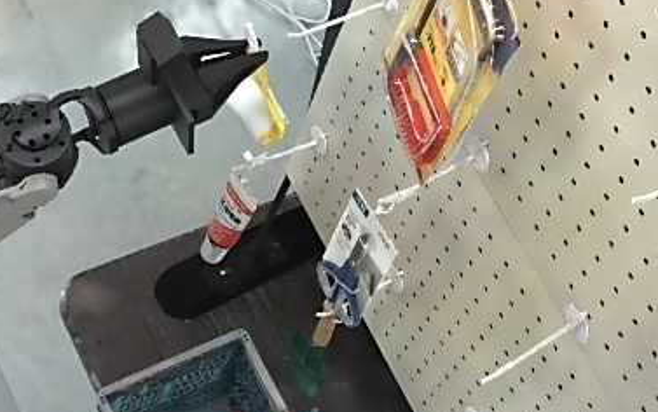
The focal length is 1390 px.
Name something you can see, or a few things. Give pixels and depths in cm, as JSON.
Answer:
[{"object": "blue scissors", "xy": [349, 266], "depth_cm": 135.2}, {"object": "green trowel", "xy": [309, 381], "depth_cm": 162.5}, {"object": "hacksaw", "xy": [459, 4], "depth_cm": 102.3}]

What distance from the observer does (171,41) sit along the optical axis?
113.0 cm

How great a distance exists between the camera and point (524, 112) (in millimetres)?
1141

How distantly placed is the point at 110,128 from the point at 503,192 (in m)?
0.34

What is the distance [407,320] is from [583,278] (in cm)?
37.3

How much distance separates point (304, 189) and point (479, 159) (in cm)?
42.8

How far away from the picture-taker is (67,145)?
3.831ft

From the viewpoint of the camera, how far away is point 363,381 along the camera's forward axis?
1.85 meters

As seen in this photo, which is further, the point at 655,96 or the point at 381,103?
the point at 381,103

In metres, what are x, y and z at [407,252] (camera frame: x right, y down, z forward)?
(0.081, 0.047, 1.434)

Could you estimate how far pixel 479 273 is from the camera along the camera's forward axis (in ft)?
4.30

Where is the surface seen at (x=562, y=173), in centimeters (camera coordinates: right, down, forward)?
(18.7, -2.6, 112.1)

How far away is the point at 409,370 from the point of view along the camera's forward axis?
153.6cm

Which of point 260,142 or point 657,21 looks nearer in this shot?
point 657,21

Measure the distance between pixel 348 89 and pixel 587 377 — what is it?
403mm

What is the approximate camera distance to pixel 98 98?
117.8 centimetres

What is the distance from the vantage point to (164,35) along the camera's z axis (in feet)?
3.71

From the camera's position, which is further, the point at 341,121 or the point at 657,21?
the point at 341,121
